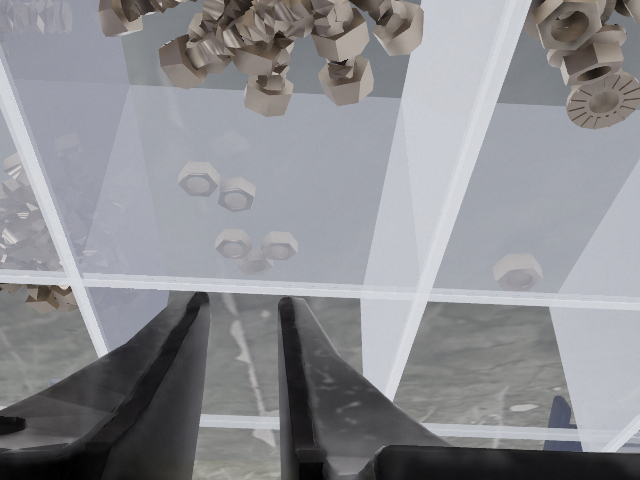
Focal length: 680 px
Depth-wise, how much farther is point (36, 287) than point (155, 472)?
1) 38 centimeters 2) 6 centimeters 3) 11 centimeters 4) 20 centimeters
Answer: 2
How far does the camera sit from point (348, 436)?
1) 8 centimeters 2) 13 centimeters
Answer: 1
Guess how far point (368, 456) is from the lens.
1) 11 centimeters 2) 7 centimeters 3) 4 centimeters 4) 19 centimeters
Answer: 2
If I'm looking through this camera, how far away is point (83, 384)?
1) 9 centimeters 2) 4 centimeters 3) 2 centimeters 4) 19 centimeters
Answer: 1
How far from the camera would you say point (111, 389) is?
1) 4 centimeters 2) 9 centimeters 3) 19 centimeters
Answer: 2
